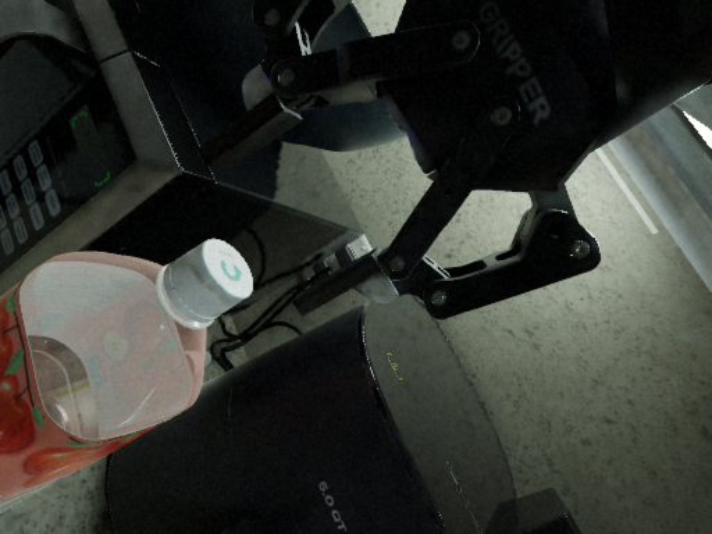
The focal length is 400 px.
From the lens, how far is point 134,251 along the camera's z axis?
28.3cm

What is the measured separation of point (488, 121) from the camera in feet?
0.403

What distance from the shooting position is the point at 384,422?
280 mm

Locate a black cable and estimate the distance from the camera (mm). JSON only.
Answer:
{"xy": [225, 360], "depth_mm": 588}

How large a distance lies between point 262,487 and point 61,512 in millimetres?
180

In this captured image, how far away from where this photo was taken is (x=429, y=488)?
27.3cm

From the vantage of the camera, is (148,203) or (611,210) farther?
(611,210)

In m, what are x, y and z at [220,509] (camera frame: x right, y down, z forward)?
(-0.107, 0.192, 0.319)

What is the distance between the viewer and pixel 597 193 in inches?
19.12

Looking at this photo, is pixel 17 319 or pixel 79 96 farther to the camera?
pixel 79 96

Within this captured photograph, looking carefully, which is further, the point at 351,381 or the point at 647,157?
the point at 647,157

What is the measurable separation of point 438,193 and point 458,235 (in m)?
0.425

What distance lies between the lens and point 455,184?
12.9 cm

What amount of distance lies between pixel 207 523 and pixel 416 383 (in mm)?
202

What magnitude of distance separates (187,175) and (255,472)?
22.6 cm

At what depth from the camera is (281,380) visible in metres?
0.325

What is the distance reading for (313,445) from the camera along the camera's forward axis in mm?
297

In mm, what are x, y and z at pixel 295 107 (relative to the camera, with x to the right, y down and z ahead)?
(-23, -60, 151)
